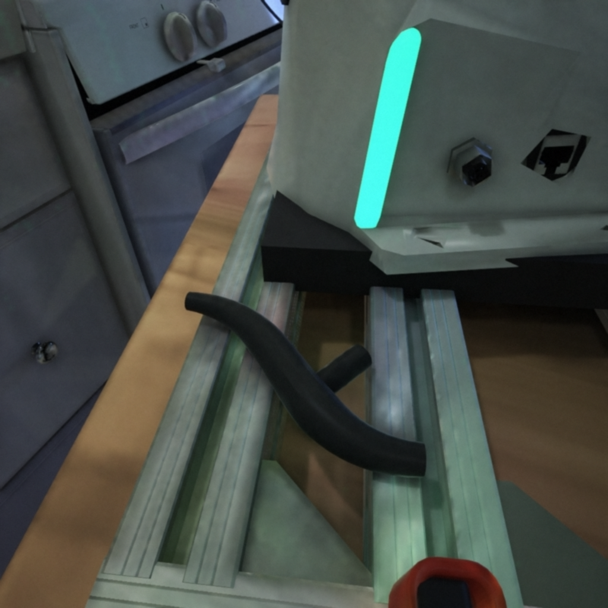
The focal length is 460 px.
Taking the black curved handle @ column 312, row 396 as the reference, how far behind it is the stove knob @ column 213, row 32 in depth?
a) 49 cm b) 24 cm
a)
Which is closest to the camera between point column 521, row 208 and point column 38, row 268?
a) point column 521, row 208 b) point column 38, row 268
a)
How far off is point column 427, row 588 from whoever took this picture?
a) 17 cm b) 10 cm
b)
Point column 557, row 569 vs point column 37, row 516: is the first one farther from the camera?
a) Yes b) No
b)
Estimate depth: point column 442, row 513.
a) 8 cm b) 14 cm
b)
